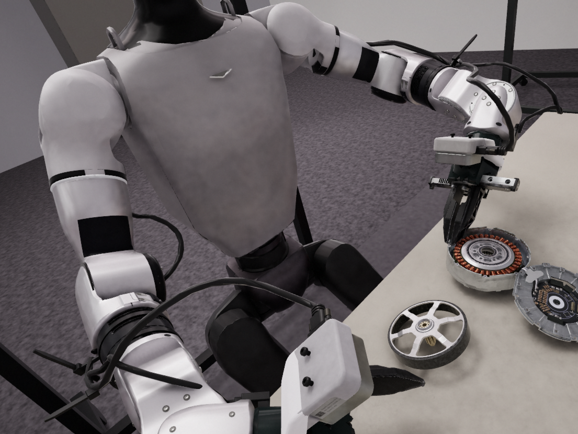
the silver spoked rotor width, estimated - 83mm
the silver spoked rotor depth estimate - 392mm
